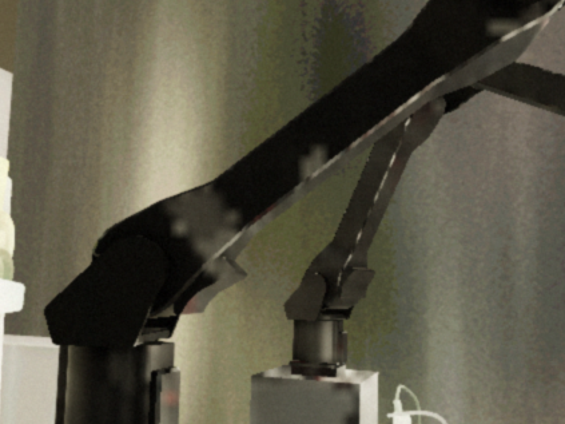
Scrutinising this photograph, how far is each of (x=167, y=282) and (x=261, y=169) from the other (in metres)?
0.08

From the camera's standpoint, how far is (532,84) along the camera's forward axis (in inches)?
27.49

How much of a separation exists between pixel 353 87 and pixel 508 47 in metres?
0.09

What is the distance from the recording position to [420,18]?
362 millimetres

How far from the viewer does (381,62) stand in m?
0.36

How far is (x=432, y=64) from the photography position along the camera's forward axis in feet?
1.19

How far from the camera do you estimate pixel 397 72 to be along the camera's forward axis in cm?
36.4

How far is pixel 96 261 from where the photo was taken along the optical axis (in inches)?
13.33

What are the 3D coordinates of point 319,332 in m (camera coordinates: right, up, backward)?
(0.049, -0.158, -0.816)

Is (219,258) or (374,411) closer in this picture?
(219,258)

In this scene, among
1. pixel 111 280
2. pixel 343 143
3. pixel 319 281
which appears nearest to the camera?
pixel 111 280

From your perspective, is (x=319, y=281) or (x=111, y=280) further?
(x=319, y=281)

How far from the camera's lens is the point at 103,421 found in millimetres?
339

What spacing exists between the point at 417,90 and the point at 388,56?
0.085ft

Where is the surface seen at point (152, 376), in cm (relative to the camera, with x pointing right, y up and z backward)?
(-7.3, -9.3, -34.8)

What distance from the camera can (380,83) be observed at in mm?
364

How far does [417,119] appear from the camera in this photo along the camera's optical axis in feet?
2.55

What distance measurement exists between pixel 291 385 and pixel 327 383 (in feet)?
0.15

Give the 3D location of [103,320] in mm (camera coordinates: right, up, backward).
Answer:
(-97, -59, -334)

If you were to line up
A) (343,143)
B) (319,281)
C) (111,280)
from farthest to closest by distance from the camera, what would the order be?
(319,281)
(343,143)
(111,280)

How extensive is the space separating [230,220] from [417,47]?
5.74 inches

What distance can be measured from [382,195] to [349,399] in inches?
10.09
